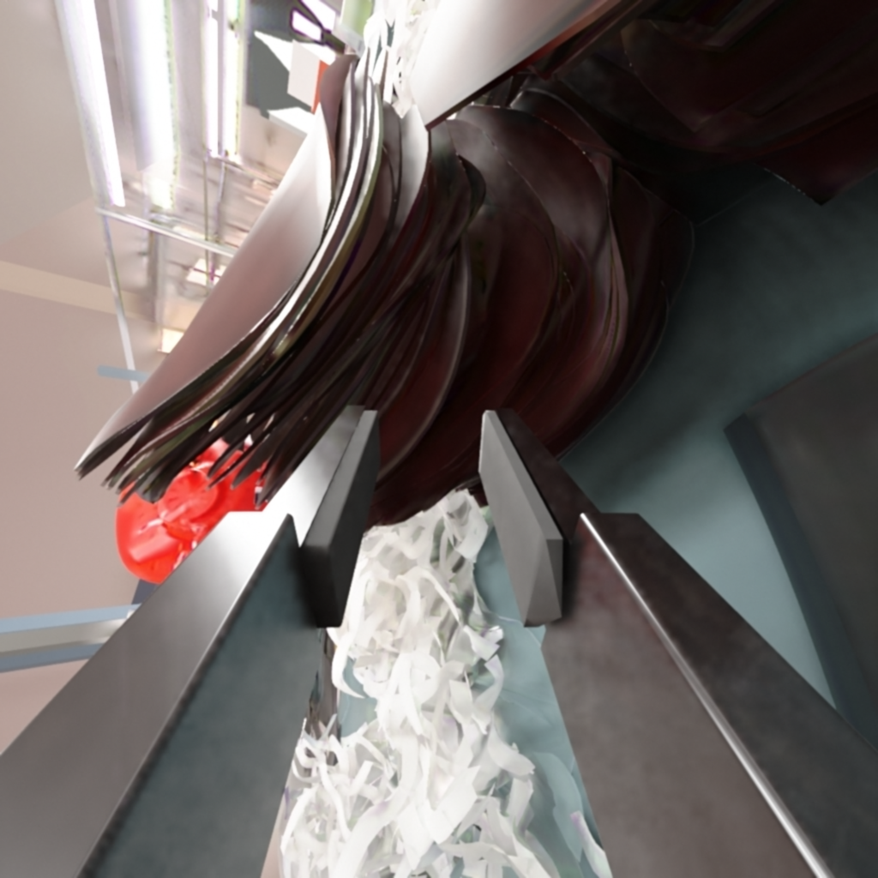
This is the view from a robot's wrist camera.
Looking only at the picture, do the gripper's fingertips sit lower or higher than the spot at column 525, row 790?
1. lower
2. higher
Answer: 2. higher
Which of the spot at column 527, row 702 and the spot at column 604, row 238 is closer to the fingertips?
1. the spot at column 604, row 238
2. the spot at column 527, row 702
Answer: 1. the spot at column 604, row 238
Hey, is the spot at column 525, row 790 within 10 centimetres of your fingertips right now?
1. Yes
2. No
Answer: 2. No
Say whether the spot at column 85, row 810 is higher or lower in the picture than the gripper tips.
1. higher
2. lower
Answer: 2. lower
